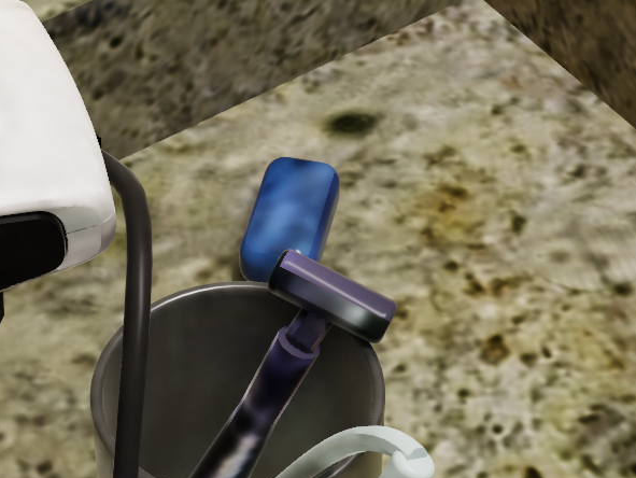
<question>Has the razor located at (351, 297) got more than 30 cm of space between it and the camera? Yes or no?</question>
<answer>Yes</answer>
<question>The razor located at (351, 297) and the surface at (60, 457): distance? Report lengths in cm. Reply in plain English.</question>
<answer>The direct distance between the razor located at (351, 297) and the surface at (60, 457) works out to 16.1 cm.</answer>
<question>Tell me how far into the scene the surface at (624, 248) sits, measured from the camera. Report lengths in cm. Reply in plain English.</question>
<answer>Along the camera's viewing axis, the surface at (624, 248) is 73.8 cm out.</answer>
